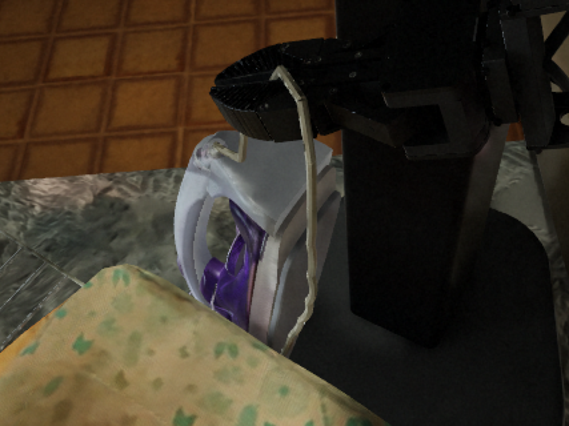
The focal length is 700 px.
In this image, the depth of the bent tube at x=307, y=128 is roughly 392 mm.
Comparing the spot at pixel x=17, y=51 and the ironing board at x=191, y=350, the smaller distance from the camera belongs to the ironing board at x=191, y=350.
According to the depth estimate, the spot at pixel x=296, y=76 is 422 mm from the camera.
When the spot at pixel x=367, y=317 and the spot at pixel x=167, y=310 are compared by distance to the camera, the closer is the spot at pixel x=167, y=310.
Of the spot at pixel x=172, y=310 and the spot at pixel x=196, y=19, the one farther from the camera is the spot at pixel x=196, y=19.
